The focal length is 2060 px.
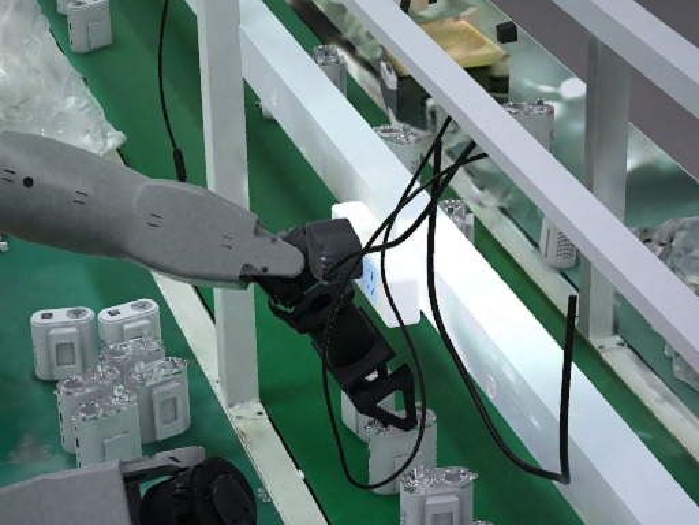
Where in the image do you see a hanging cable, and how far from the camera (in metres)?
(385, 285), 1.636 metres

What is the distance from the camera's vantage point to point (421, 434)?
5.343 feet

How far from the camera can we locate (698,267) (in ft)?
8.045

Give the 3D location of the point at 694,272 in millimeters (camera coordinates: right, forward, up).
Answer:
(411, 2461, -12)

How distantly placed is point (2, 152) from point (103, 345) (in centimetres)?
42.2

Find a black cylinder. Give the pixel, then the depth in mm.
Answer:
(176,159), 2467 mm

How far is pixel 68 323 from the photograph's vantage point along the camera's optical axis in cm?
237.7

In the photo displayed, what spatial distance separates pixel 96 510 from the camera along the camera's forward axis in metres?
1.445

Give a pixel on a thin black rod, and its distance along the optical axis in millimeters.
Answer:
[568, 332], 1306 millimeters

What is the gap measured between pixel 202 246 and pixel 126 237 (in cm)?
7.7

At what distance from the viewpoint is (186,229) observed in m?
2.009

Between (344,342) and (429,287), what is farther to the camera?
(344,342)

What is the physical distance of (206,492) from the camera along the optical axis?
1448 mm

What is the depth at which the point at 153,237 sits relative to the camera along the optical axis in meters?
2.011

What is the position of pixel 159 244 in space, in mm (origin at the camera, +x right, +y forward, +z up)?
(-185, 2010, 18)

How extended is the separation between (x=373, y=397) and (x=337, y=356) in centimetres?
5.5

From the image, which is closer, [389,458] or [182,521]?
[182,521]

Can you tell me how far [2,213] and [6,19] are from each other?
3.641 ft

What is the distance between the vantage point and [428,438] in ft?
7.105
